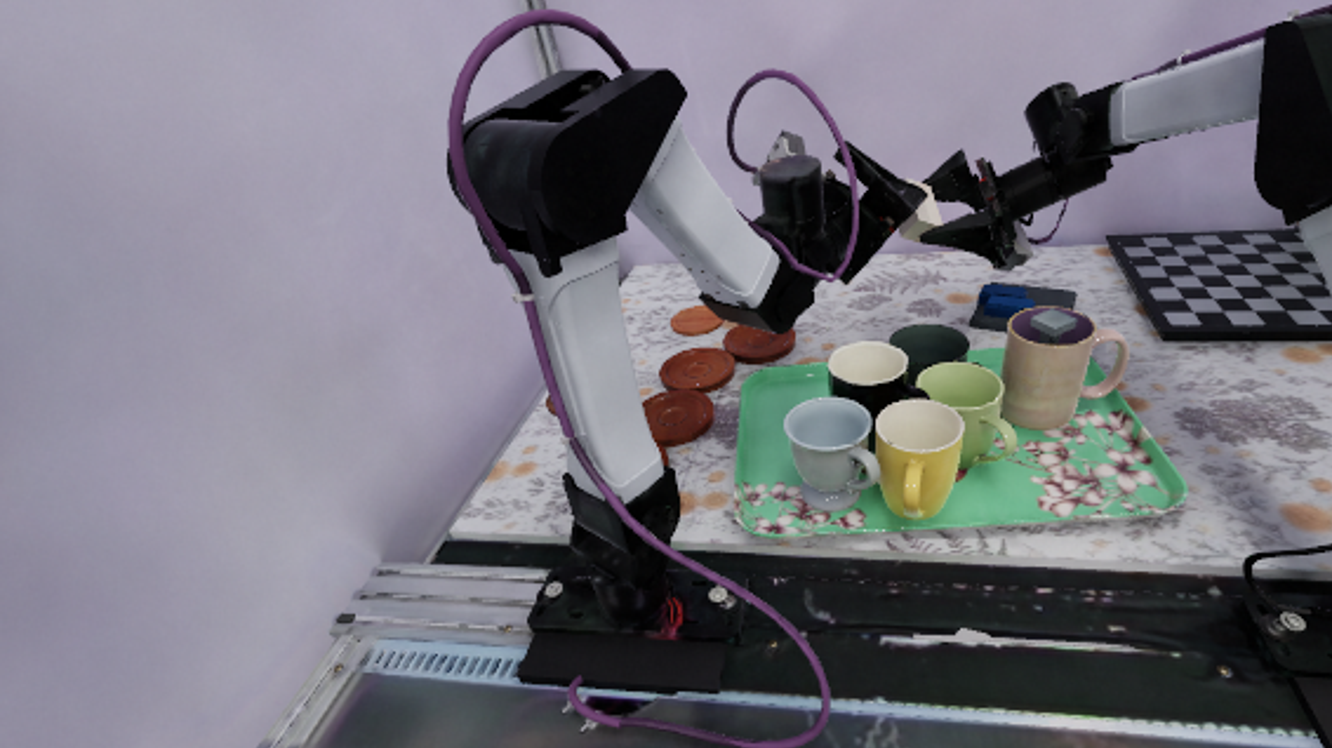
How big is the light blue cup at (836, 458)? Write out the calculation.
Real span ~ 11.9 cm
Edge pixels: (821, 397), (849, 507)
Span in pixels = sqrt((849 - 821)**2 + (507 - 397)**2) = 114 px
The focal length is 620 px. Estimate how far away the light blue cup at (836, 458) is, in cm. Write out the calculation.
Depth = focal length * real span / span in pixels = 620 * 11.9 / 114 = 64.7 cm
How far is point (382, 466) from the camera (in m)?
0.684
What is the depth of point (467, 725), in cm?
51.9
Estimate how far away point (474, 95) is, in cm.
84.0
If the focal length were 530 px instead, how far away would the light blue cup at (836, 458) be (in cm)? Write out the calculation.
Depth = focal length * real span / span in pixels = 530 * 11.9 / 114 = 55.3 cm
